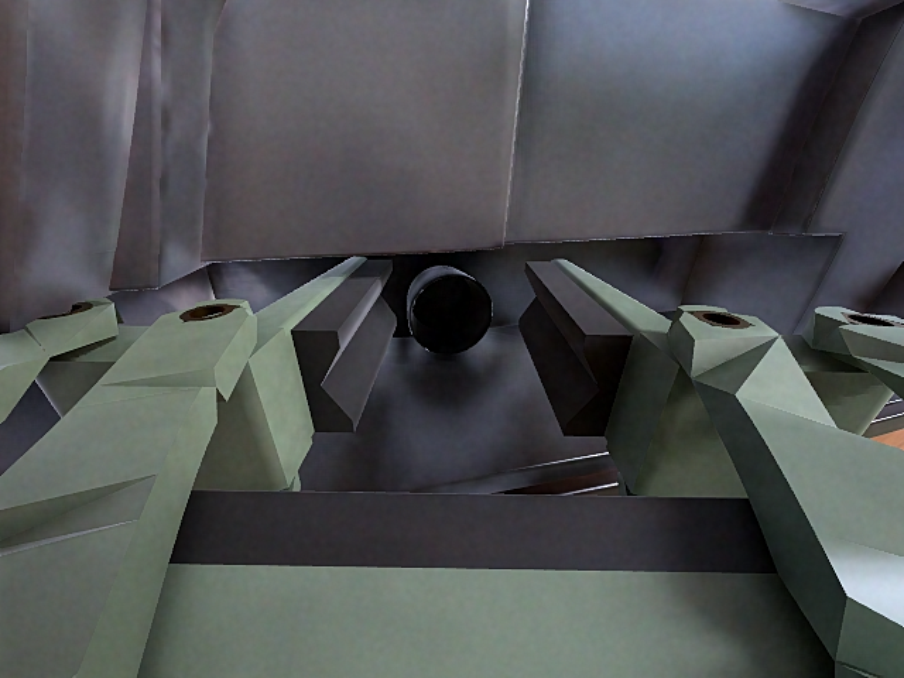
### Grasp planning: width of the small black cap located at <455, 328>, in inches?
1.1

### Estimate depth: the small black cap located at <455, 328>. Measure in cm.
12.4

